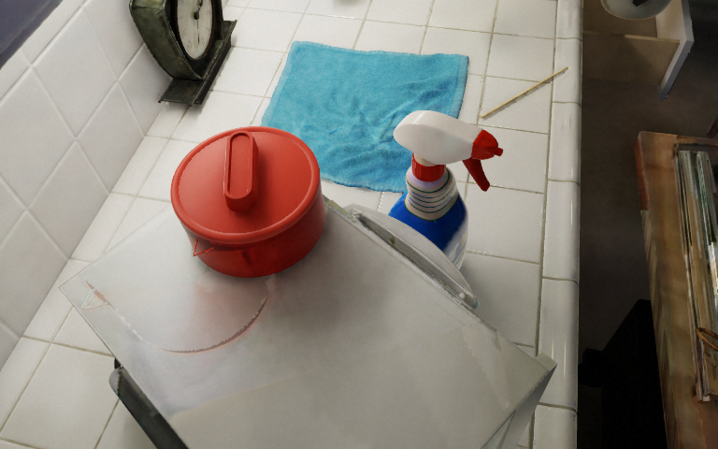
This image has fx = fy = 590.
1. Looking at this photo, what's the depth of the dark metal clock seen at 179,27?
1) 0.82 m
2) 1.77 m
1
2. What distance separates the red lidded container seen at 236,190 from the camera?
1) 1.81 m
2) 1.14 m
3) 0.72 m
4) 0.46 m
4
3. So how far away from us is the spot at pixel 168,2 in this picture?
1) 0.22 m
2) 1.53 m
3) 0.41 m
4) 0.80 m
4
